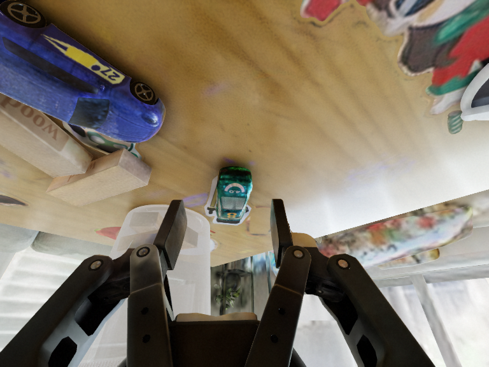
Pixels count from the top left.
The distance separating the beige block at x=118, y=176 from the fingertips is 2.9 in.
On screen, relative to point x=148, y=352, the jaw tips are higher.
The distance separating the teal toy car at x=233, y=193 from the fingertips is 0.6 in.
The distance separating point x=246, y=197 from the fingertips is 0.9 in.
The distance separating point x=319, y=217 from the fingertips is 4.9 in.
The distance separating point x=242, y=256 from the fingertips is 9.0 in.
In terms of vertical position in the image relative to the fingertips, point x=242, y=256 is further down.
